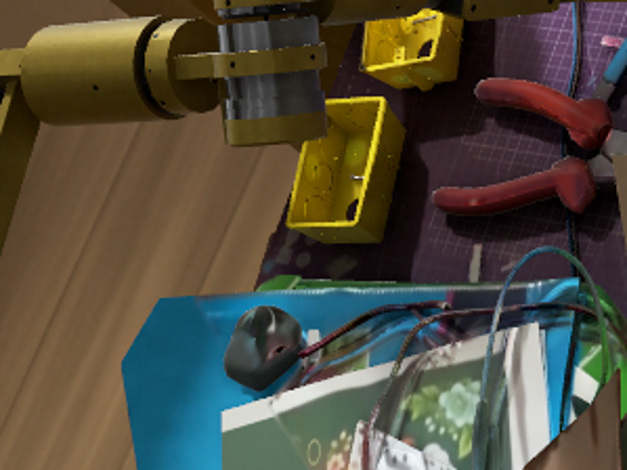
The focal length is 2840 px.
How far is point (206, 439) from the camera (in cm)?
205.0
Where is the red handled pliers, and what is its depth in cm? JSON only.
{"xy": [569, 187], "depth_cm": 200.9}
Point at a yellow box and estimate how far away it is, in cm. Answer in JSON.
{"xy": [319, 175], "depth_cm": 213.2}
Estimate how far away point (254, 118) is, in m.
1.73
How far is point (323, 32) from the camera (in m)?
2.63
